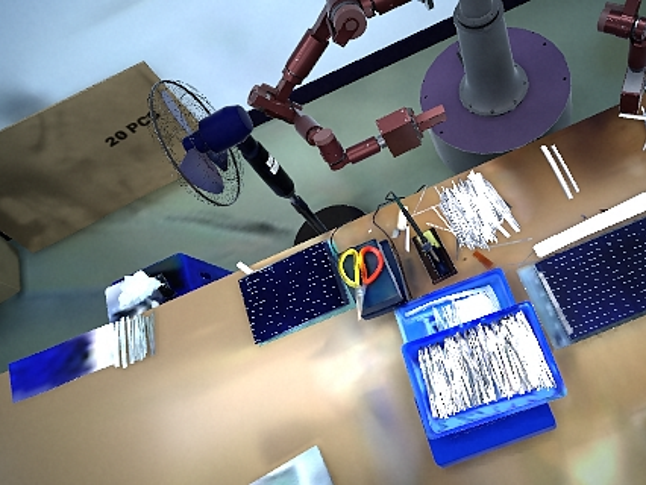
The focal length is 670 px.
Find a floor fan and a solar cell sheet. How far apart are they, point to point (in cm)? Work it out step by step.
Floor fan: at (226, 118), depth ~ 189.4 cm
Solar cell sheet: at (593, 299), depth ~ 163.1 cm
Offset across the image ~ 106.7 cm
Depth offset = 189.4 - 163.1 = 26.3 cm
Total distance = sqrt(offset across the image**2 + depth offset**2) = sqrt(106.7**2 + 26.3**2) = 109.9 cm
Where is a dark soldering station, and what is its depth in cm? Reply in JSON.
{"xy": [379, 305], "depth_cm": 173.8}
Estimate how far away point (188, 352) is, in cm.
193.6
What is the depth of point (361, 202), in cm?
282.4
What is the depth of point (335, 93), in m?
3.09
